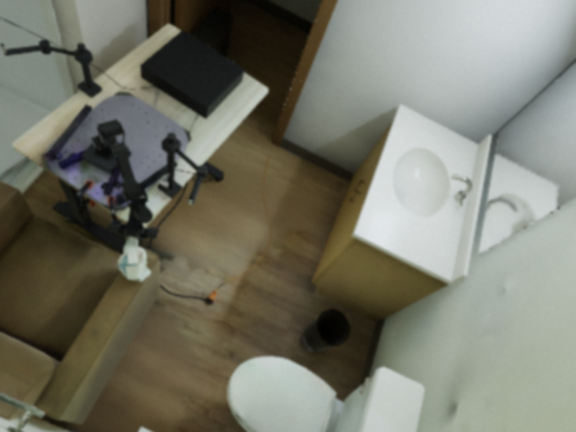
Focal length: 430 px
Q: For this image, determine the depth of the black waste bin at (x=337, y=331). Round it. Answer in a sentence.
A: The z-distance from the camera to the black waste bin at (x=337, y=331) is 8 feet.
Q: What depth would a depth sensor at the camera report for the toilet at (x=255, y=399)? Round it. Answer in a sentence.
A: Relative to the camera, the toilet at (x=255, y=399) sits at a depth of 6 feet.
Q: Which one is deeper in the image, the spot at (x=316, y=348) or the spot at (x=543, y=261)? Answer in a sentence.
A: Depth comparison of the spot at (x=543, y=261) and the spot at (x=316, y=348): the farther is the spot at (x=316, y=348).
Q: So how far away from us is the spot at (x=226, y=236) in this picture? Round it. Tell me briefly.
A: The depth of the spot at (x=226, y=236) is 9 feet.
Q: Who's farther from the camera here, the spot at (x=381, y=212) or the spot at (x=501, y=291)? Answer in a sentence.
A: Measured from the camera, the farther of the spot at (x=381, y=212) and the spot at (x=501, y=291) is the spot at (x=381, y=212).
